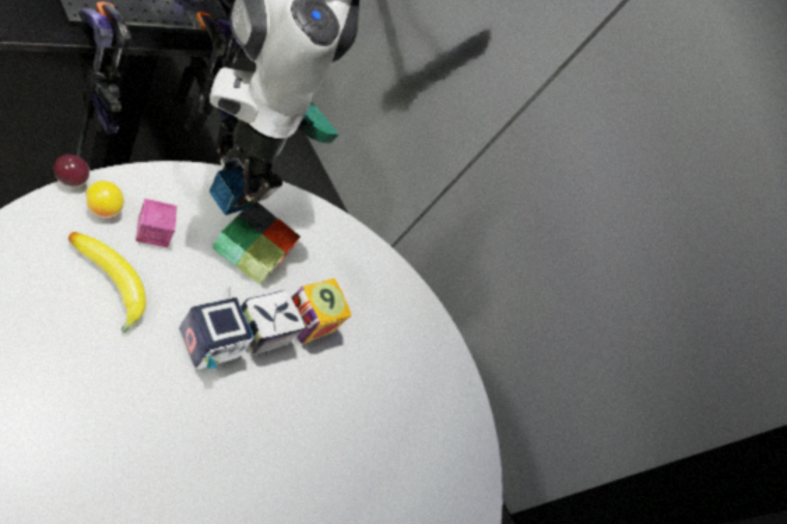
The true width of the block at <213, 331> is 10.6 centimetres.
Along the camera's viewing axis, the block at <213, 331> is 92.3 centimetres out.
